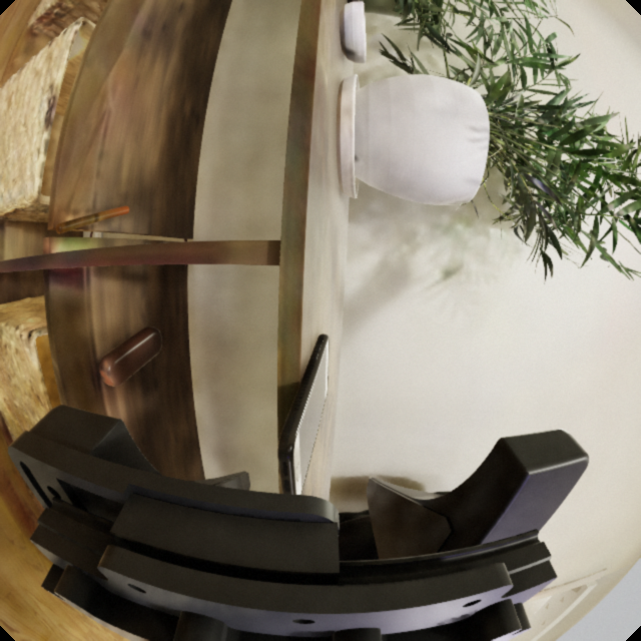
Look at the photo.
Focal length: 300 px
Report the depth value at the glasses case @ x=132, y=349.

Its depth is about 39.6 cm.

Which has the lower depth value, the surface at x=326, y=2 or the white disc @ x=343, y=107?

The surface at x=326, y=2, I think.

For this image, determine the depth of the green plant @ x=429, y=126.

Somewhere near 25.0 cm.

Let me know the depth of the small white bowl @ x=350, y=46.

Looks like 25.6 cm.

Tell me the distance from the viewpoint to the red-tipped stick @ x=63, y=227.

Maybe 24.9 cm.

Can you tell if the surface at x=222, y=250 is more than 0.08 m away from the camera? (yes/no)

yes

